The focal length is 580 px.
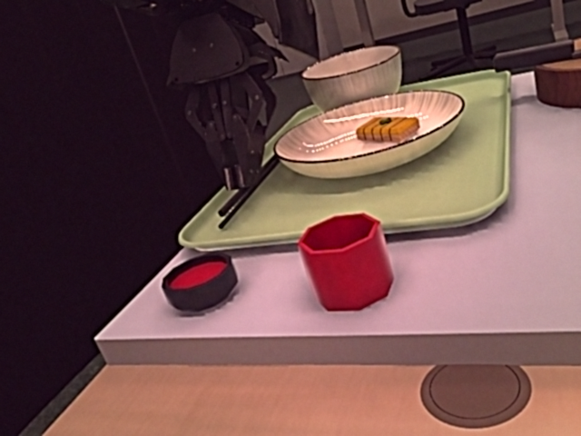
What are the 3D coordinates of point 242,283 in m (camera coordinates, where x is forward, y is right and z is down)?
(0.404, -0.033, 0.046)

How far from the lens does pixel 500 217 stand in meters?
0.384

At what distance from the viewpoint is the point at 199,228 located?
19.85 inches

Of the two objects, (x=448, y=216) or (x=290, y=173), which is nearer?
(x=448, y=216)

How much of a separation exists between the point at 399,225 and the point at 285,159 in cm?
16.0

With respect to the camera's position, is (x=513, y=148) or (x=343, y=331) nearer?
(x=343, y=331)

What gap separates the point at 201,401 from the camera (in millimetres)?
333

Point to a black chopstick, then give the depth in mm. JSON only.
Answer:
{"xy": [235, 200], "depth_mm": 494}

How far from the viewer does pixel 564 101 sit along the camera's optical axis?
530 millimetres

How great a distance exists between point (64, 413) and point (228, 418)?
0.120m

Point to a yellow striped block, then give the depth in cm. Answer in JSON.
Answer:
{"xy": [369, 131], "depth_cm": 55.7}

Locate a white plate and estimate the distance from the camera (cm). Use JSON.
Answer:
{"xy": [339, 152], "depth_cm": 56.7}

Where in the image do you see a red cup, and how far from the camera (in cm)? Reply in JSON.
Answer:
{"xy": [349, 271], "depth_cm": 32.1}

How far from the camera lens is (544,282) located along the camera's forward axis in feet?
1.006

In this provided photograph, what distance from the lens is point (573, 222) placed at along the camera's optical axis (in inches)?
13.87

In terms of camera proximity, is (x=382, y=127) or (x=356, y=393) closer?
(x=356, y=393)

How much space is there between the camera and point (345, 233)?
1.190 feet

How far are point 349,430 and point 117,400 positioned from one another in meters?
0.158

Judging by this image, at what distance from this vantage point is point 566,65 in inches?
20.77

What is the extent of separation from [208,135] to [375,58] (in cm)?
29.6

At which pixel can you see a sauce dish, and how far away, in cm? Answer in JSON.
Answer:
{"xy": [190, 283], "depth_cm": 39.3}

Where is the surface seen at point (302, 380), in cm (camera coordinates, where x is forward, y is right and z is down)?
(32.5, 0.7, 9.1)
